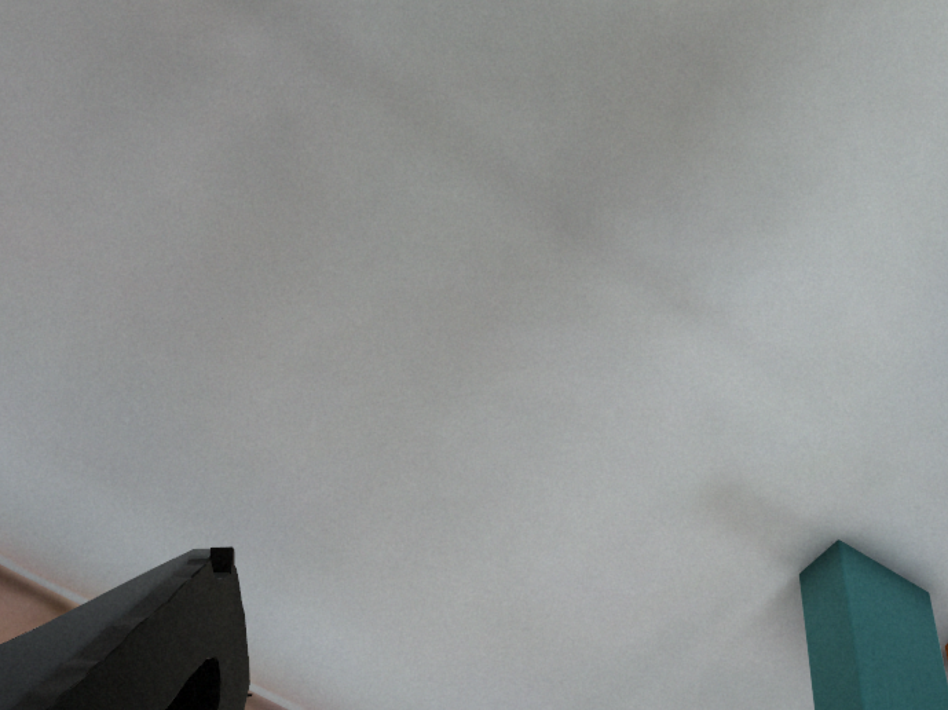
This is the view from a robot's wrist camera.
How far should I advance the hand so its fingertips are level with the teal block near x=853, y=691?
134mm.
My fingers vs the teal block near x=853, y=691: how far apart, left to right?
From here, 40mm to the right.
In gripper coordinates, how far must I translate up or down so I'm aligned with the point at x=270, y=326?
The up/down offset of the point at x=270, y=326 from the tool axis, in the end effector's frame, is 59mm down.
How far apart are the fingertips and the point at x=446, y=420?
Something like 199mm.
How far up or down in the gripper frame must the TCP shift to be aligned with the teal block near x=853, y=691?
The teal block near x=853, y=691 is 127mm down.
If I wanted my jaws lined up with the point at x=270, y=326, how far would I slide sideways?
That's 82mm to the left.
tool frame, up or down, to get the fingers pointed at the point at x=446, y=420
Move down.
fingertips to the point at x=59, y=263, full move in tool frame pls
Move 123mm to the left, 43mm down and 168mm forward.
